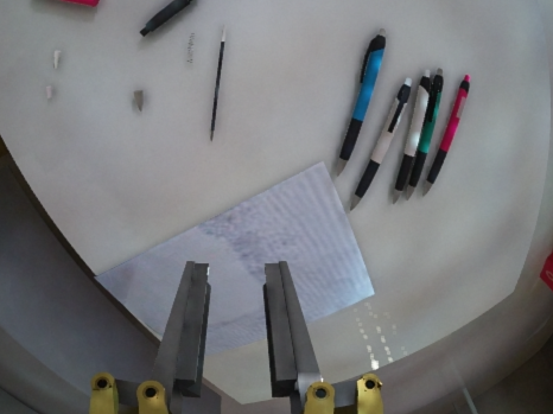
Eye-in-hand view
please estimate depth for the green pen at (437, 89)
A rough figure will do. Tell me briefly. That's 21 centimetres.
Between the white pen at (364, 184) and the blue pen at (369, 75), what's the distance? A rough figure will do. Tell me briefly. Best guess: 10 centimetres.
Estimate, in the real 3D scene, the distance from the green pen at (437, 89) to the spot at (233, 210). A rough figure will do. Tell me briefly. That's roughly 23 centimetres.
